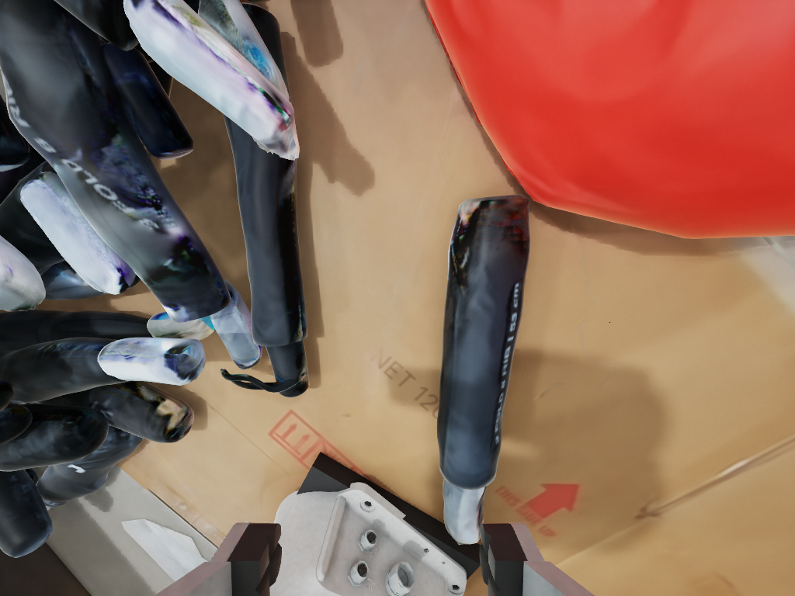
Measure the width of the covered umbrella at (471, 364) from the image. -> 58 mm
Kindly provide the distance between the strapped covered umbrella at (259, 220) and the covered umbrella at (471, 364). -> 201 mm
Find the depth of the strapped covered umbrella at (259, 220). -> 259 mm
